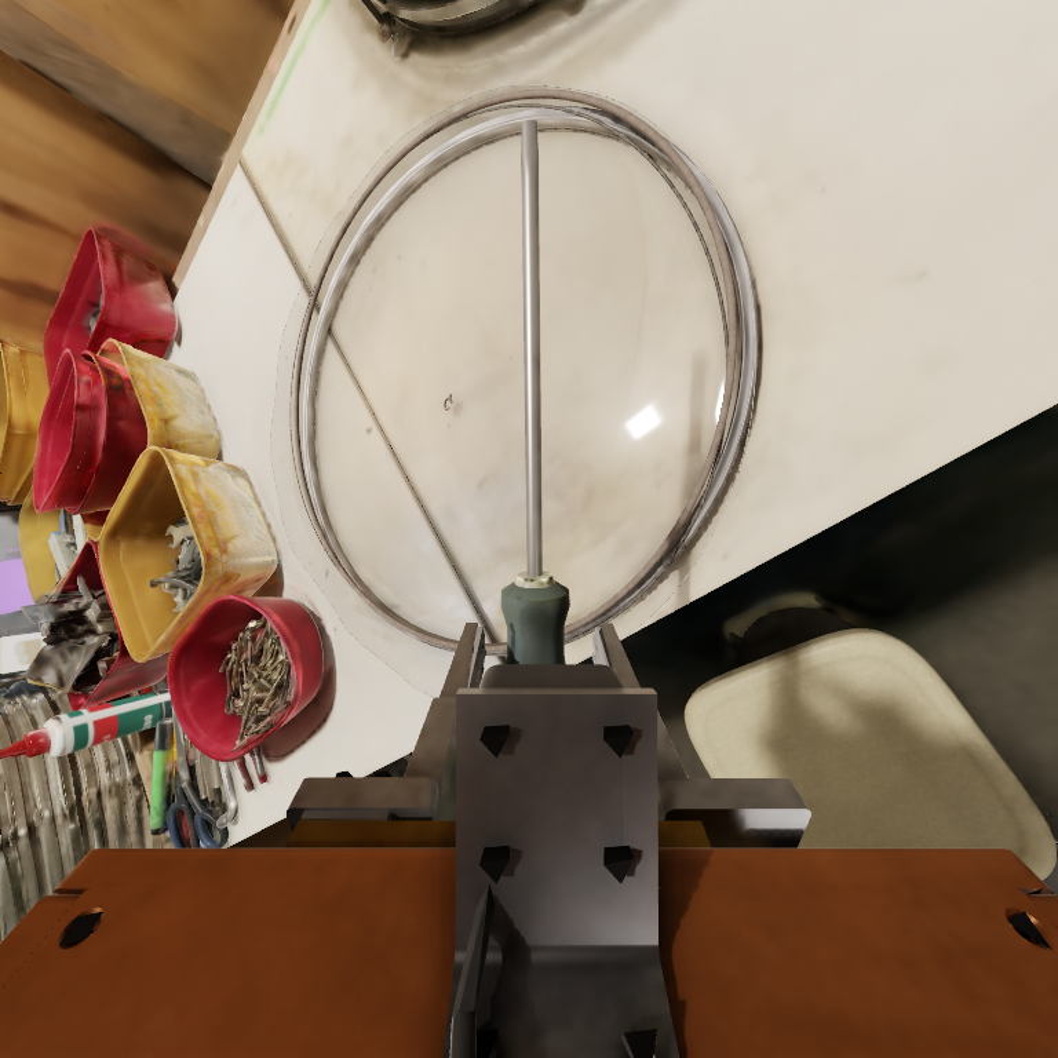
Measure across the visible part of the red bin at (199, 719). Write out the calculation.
True span ≈ 14.4 cm
Edges: (198, 613), (286, 723)
Apparent span = √((286 − 198)² + (723 − 613)²) = 141 px
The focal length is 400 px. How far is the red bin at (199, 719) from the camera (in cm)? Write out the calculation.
Depth = focal length × true span ÷ apparent span = 400 × 14.4 ÷ 141 = 40.9 cm
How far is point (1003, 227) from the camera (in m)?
0.18
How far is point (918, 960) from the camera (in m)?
0.06
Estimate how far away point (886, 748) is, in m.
0.48
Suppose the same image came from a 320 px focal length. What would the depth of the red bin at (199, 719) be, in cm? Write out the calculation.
Depth = focal length × true span ÷ apparent span = 320 × 14.4 ÷ 141 = 32.7 cm
